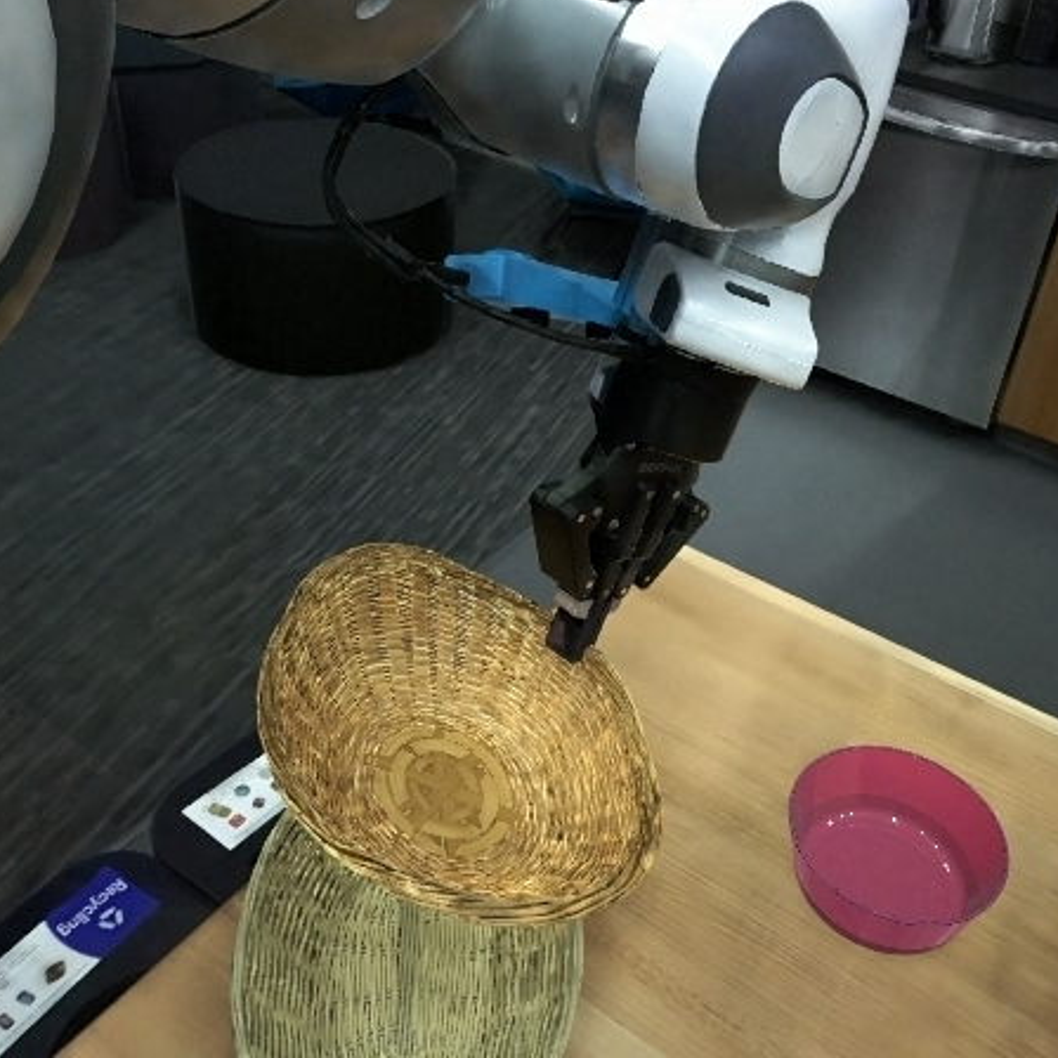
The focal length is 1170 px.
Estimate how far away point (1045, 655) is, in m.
2.306
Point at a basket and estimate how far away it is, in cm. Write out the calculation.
Position in the image: (447, 792)
Edges: (267, 649), (660, 846)
Size in pixels = √((660 - 267)² + (846 - 649)²) = 440 px
True size ≈ 21.0 cm
Depth = focal length × true size / size in pixels = 1170 × 21.0 / 440 = 55.8 cm
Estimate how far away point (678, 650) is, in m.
0.818
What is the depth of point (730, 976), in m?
0.617
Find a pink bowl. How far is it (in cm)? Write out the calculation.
Position in the image: (905, 820)
Edges: (793, 850), (1008, 850)
Size in pixels = 1008 - 793 = 215 px
True size ≈ 11.9 cm
Depth = focal length × true size / size in pixels = 1170 × 11.9 / 215 = 64.8 cm
